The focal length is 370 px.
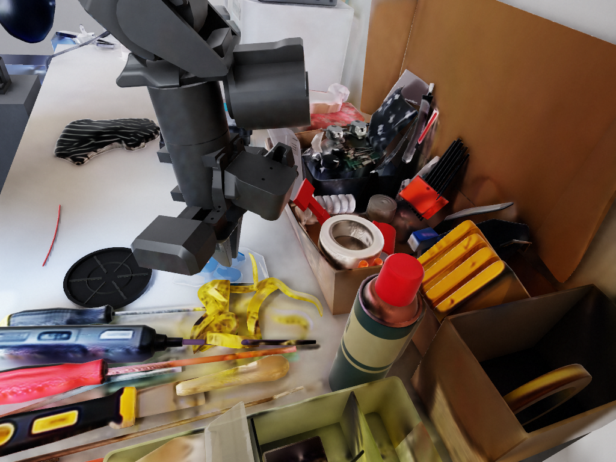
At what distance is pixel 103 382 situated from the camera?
335mm

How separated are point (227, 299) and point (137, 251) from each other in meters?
0.129

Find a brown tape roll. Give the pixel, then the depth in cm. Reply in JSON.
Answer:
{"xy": [554, 382], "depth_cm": 28.4}

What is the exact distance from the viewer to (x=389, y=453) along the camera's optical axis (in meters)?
0.332

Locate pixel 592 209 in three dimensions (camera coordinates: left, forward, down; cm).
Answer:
(-25.8, 34.0, -2.0)

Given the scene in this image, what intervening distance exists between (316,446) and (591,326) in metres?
0.295

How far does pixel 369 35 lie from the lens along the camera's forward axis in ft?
1.877

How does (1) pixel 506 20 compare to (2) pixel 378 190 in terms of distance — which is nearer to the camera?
(1) pixel 506 20

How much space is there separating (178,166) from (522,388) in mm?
331

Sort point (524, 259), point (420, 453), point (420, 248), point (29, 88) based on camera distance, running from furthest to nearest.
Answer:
point (29, 88), point (420, 248), point (524, 259), point (420, 453)

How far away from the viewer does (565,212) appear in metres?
0.371

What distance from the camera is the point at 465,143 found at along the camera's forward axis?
49.0 cm

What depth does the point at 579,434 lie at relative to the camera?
351mm

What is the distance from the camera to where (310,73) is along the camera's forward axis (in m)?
0.703

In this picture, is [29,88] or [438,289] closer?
[438,289]

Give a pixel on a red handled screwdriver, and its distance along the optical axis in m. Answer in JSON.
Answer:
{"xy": [50, 384], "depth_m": 0.316}

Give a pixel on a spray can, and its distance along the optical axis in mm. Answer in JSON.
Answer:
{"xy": [371, 352], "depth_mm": 297}

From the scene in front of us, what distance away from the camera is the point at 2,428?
0.976 feet

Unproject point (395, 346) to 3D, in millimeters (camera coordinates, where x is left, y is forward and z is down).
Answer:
(-68, 291, 89)

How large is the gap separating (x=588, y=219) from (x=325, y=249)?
25.5 centimetres
